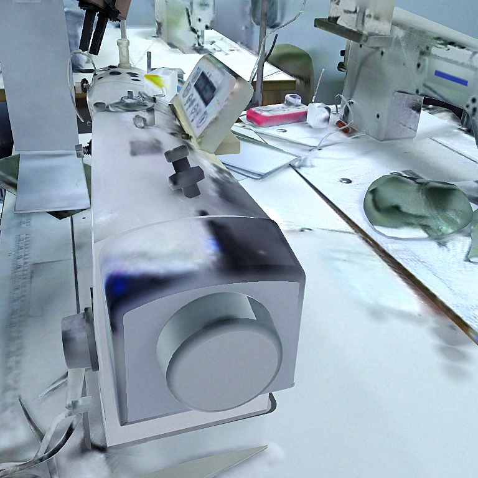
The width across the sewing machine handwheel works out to 2.8 in.
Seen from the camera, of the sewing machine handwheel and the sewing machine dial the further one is the sewing machine dial.
